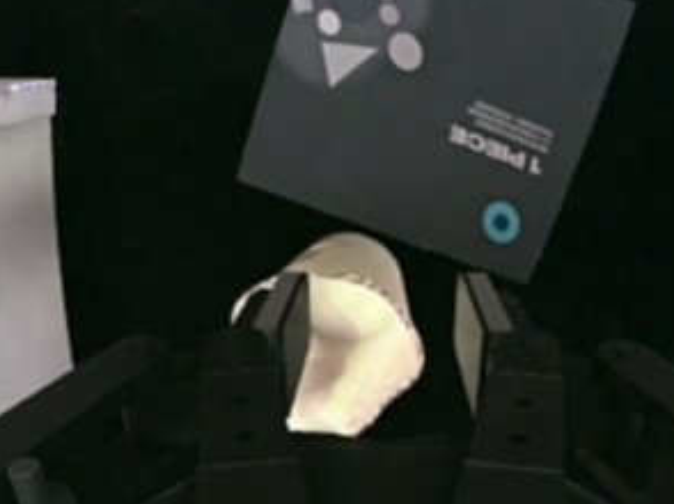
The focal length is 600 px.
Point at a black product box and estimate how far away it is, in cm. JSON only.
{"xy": [406, 108], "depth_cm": 19.0}
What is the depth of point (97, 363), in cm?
10.0
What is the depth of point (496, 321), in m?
0.123
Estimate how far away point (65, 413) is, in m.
0.083
